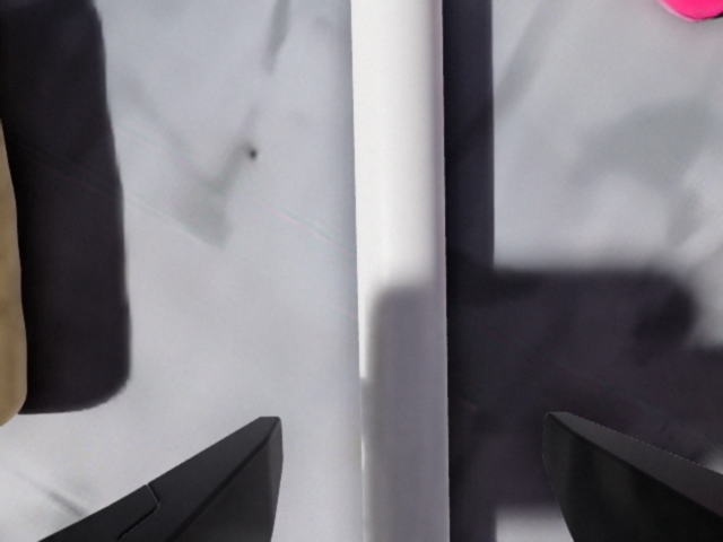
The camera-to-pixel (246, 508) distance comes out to 80 mm.
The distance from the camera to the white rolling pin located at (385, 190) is 112 mm.
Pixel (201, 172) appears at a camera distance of 131 mm.
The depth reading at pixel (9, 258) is 120 mm.
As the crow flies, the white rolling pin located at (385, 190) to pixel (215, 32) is 60 mm.
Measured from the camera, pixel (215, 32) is 130 mm away.
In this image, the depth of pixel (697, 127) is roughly 131 mm.
